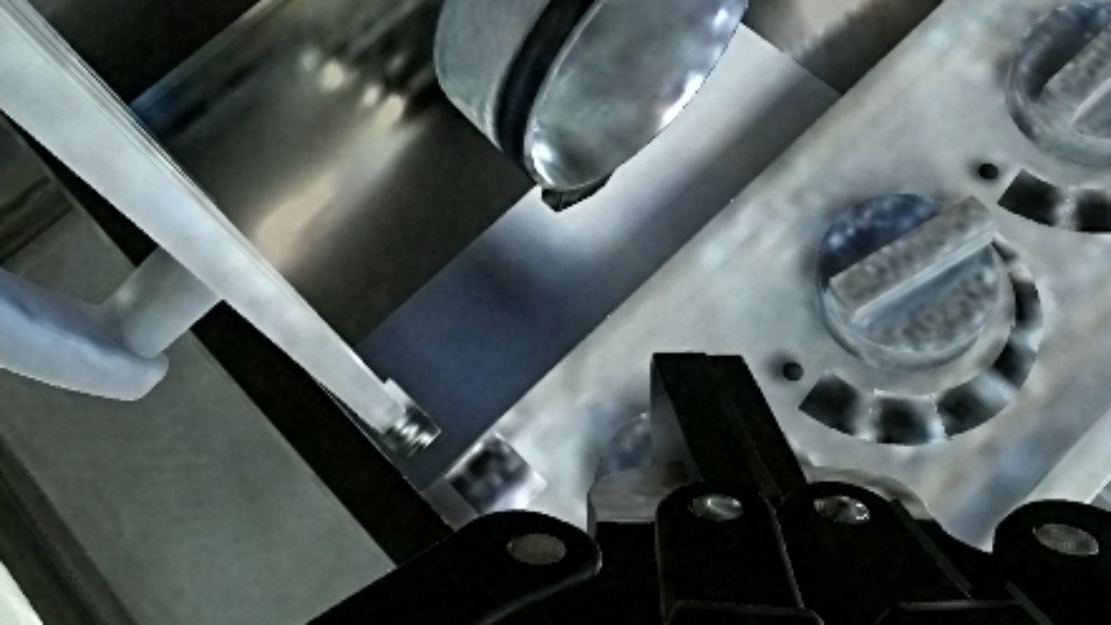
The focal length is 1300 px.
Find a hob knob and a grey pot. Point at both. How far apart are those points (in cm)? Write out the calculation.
Hob knob: at (888, 273), depth ≈ 28.1 cm
Grey pot: at (545, 6), depth ≈ 43.6 cm
Gap in the image plane ≈ 9.8 cm
Depth gap = 43.6 - 28.1 = 15.5 cm
Total distance = sqrt(gap in the image plane^2 + depth gap^2) = sqrt(9.8^2 + 15.5^2) = 18.3 cm
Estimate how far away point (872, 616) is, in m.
0.107
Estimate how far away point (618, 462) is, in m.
0.280
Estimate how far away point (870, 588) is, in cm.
11.1
